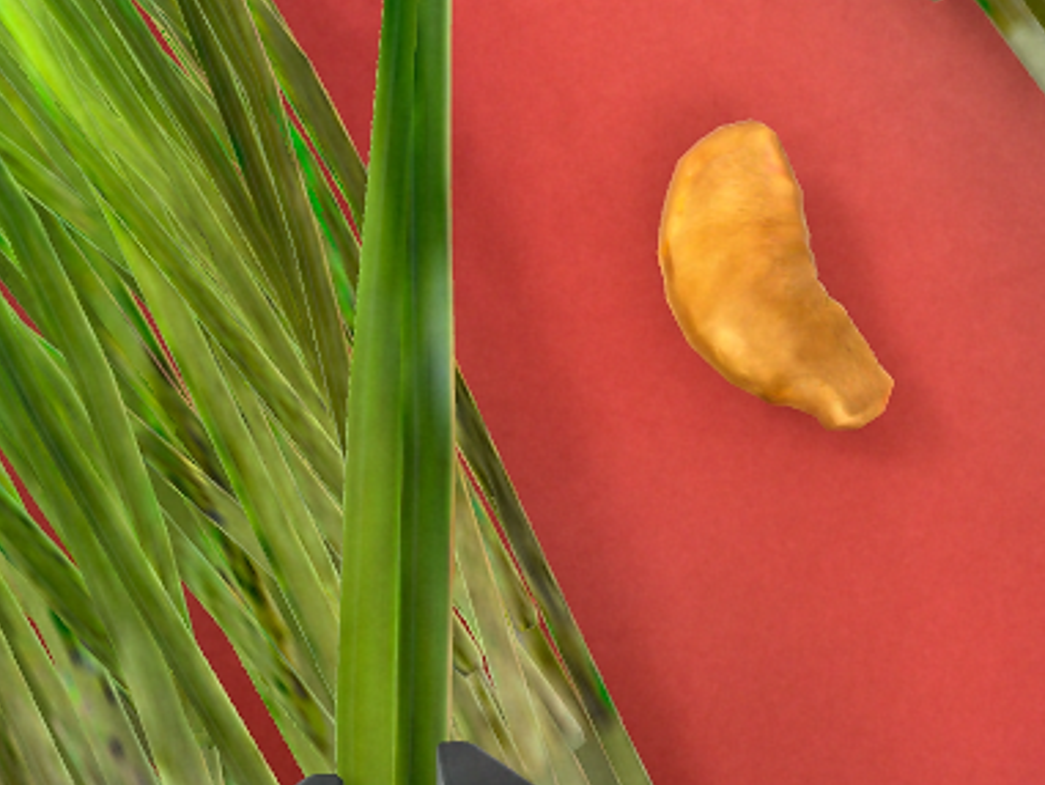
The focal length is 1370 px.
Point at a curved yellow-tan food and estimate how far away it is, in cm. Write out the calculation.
Pixel: (761, 297)
Edge pixels: (689, 148), (815, 416)
Size in pixels = √((815 - 689)² + (416 - 148)²) = 296 px
Actual size ≈ 4.2 cm
Distance from the camera = focal length · actual size / size in pixels = 1370 · 4.2 / 296 = 19.4 cm
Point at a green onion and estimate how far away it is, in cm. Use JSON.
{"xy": [401, 432], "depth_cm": 10.9}
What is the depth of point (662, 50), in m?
0.214
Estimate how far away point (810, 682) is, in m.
0.192
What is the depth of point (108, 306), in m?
0.190
